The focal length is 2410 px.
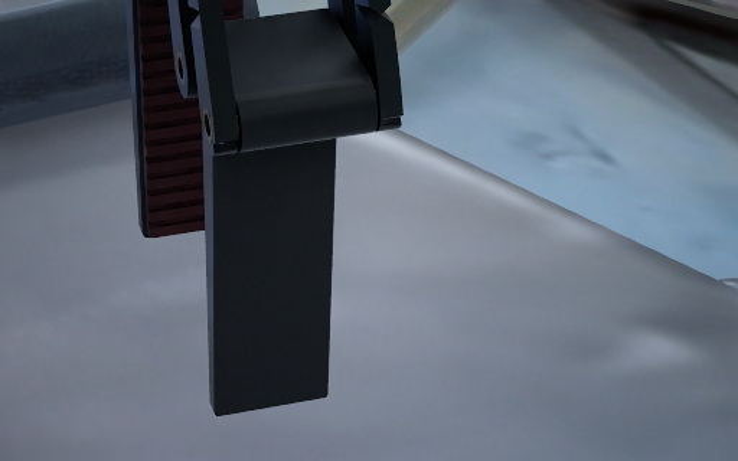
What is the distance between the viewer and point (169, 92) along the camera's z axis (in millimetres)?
495

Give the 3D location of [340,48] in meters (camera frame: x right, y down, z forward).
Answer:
(-0.005, -0.031, 0.415)

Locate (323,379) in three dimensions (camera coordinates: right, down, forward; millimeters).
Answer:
(-9, 29, 469)

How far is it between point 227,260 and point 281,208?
14 mm

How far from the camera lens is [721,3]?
211.7 cm

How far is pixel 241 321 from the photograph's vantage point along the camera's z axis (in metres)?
0.45

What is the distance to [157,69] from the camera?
19.33 inches

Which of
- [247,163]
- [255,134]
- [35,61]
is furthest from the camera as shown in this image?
[35,61]

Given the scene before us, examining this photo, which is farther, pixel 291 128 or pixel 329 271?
pixel 329 271

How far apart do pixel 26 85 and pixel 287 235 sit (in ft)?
0.90

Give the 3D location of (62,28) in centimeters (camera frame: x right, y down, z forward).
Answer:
(-9.0, -5.9, 70.3)

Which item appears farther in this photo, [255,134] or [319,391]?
[319,391]

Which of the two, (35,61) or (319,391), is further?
(35,61)

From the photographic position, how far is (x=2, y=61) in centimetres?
69.6

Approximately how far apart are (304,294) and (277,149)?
3.5 centimetres

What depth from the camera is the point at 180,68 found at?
16.57 inches

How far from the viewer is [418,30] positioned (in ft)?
6.78

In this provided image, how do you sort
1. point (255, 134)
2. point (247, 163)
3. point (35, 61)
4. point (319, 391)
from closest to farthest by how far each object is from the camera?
point (255, 134) → point (247, 163) → point (319, 391) → point (35, 61)

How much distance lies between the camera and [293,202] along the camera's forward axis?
17.32 inches

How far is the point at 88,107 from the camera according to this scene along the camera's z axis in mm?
721

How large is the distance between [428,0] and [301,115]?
1687mm

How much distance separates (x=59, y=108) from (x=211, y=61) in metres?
0.32

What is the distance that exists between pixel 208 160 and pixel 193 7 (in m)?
0.04
